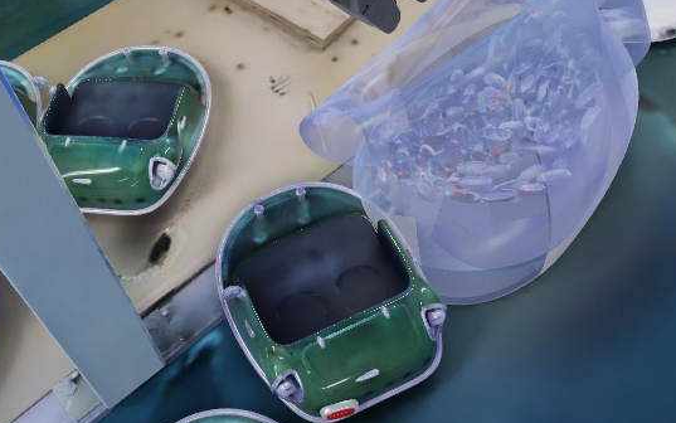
Now find how far the clear plastic bag seen at [408, 144] is from the surface at [91, 56]. (in centimeters) No need to be exact. Number only.

37

How far away does the surface at [91, 56] sit from the point where this was shot? (in centimeters) No need to be exact. Number only.

78

For this image, determine the depth of the clear plastic bag seen at [408, 144]. (in centimeters) No need to be exact. Number only.

57

Depth of the surface at [84, 25] from the viewer? (in centimeters) No need to be exact. Number only.

81

I want to know how far the surface at [525, 311] is from the camera. (in centimeters) No need to be exact. Number only.

61

